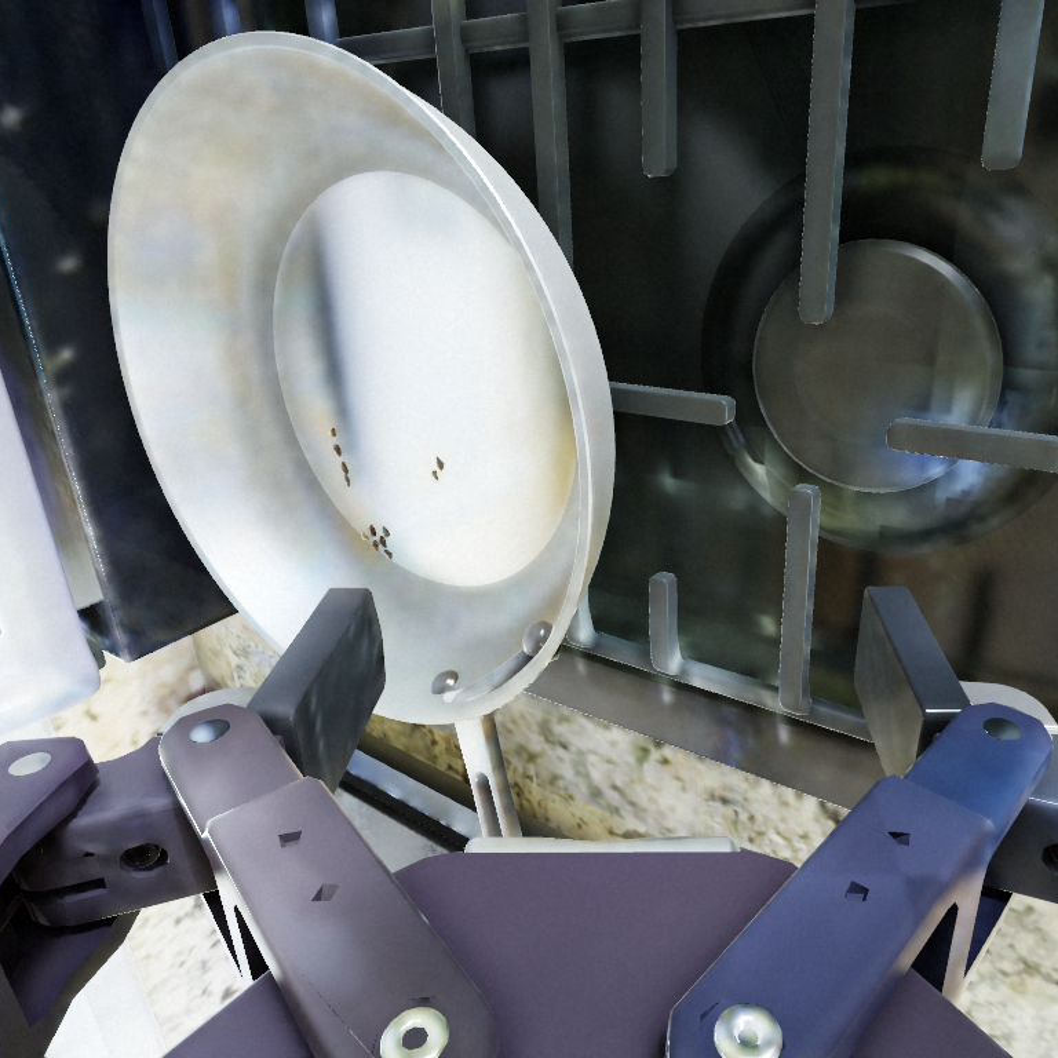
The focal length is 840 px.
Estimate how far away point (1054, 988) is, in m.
0.335
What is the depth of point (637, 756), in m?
0.417
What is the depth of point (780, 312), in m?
0.305
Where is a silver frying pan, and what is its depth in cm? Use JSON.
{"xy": [397, 386], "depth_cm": 37.6}
